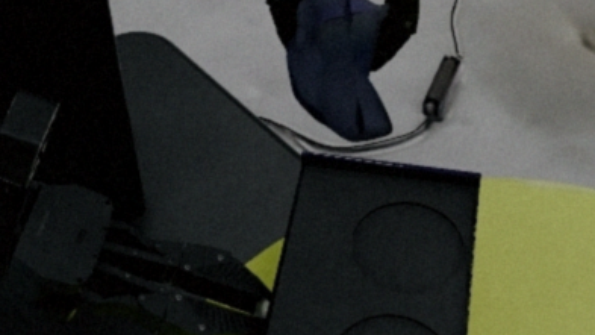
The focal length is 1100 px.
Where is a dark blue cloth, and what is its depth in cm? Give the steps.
Position in the image: (329, 18)
Edges: (287, 69), (370, 66)
Span in the image = sqrt((370 - 287)^2 + (69 - 66)^2) = 83 px
Actual span: about 6.8 cm
Depth = focal length * actual span / span in the image = 1100 * 6.8 / 83 = 90.1 cm
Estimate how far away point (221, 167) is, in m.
1.472
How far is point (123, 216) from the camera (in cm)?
138.5
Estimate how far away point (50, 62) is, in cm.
115.4
